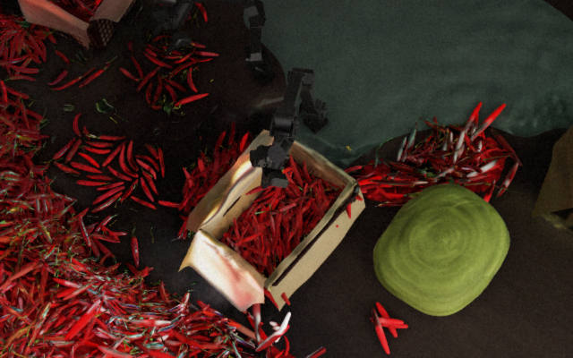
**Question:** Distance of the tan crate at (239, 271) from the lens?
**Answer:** 13.0 feet

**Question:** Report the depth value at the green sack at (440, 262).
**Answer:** 13.1 feet

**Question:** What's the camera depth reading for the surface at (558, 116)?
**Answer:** 14.3 feet

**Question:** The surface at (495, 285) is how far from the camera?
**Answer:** 13.4 feet

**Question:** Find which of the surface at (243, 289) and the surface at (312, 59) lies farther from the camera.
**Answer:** the surface at (312, 59)

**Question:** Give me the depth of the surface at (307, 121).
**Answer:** 14.4 feet

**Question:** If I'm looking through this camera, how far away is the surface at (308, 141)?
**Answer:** 14.5 feet

